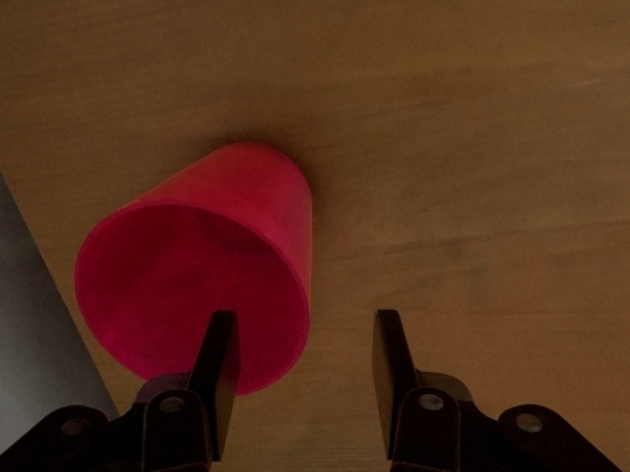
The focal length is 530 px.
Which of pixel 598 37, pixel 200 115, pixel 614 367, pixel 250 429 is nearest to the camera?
pixel 598 37

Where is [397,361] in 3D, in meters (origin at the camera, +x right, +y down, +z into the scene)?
(0.020, 0.030, 0.127)

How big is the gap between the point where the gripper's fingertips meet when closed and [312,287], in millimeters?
104

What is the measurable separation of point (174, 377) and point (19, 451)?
36mm

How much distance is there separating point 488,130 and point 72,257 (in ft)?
0.69

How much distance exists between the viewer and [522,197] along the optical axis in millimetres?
226

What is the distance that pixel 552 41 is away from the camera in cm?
19.5

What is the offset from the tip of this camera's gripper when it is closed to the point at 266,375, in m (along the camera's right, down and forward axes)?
(-0.014, 0.019, 0.025)

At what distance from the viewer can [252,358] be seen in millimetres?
195

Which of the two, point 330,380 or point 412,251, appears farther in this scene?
point 330,380

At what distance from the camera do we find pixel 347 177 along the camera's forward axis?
23.2 centimetres

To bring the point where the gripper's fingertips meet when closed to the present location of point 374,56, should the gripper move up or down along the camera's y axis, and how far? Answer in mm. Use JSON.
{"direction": "up", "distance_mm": 100}

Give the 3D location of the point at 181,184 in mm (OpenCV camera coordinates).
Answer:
(-42, -16, 166)

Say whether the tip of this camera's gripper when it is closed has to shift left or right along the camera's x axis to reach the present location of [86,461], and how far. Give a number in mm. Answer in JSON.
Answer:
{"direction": "left", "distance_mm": 41}

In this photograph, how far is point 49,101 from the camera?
233 millimetres

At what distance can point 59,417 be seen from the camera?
106mm

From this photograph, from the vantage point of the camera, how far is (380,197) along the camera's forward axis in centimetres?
23.4

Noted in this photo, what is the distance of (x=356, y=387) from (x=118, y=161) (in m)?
0.17

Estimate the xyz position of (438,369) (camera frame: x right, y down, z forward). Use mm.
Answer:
(65, 70, 276)

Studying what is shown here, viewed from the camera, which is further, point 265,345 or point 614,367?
point 614,367

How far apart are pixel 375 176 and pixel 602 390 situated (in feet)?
0.54

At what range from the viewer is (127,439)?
108 millimetres

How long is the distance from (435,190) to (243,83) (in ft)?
0.31

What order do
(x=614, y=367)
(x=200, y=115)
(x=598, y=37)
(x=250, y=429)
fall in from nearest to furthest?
(x=598, y=37)
(x=200, y=115)
(x=614, y=367)
(x=250, y=429)

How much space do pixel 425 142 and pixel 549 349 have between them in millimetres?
126

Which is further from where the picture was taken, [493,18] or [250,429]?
[250,429]

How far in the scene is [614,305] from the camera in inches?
9.64
